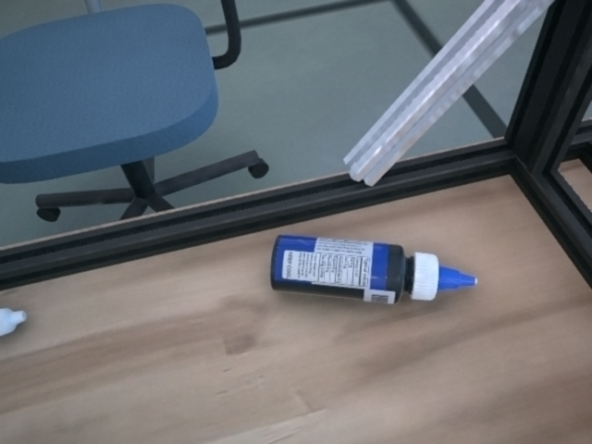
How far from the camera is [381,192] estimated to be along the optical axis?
1.109 feet

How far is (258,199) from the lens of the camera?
0.334 meters

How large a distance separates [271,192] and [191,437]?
0.523 feet

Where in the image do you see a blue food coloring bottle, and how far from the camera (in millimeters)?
[330,277], 281 millimeters

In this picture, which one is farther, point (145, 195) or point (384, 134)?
point (145, 195)

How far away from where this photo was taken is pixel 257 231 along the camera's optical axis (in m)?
0.340

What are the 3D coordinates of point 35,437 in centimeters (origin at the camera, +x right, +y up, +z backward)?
(-14.1, -11.7, -26.6)

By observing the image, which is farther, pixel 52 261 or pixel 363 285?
pixel 52 261

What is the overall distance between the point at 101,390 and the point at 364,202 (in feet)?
0.668

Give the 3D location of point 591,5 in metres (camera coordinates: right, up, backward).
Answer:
(0.151, 0.111, -0.250)

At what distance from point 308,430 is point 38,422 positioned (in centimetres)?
15.0

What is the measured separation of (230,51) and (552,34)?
81.6 cm

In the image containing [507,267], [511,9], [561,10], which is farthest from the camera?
[507,267]

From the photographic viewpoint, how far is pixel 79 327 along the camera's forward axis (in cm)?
30.6

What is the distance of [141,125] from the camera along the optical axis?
84.3 cm

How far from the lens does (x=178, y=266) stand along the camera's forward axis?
1.079ft

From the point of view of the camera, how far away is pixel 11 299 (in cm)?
32.3

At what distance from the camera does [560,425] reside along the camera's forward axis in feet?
0.820
